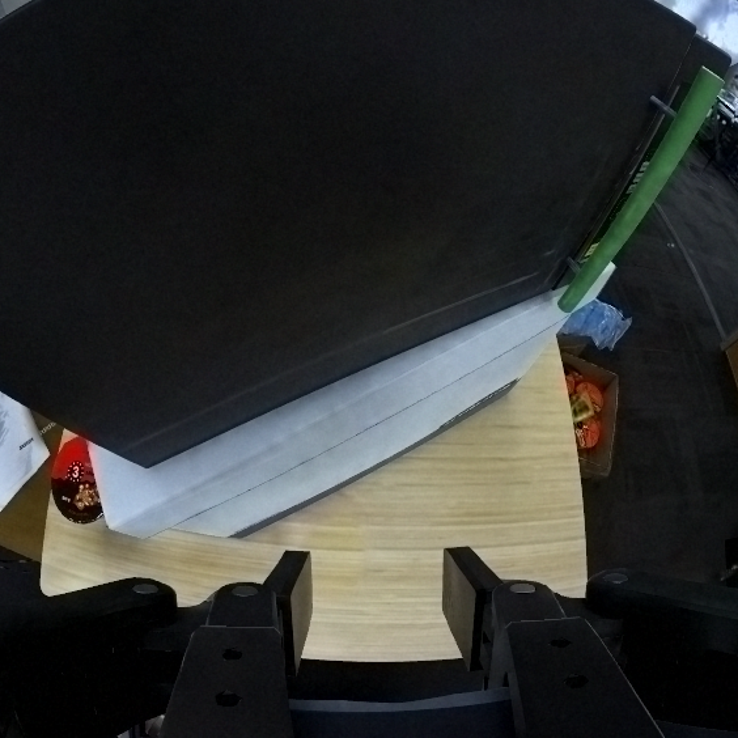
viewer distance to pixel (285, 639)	6.6 cm
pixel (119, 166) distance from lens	7.7 cm
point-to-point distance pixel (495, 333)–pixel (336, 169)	22.1 cm
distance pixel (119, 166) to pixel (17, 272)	4.6 cm
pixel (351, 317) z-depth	20.3 cm
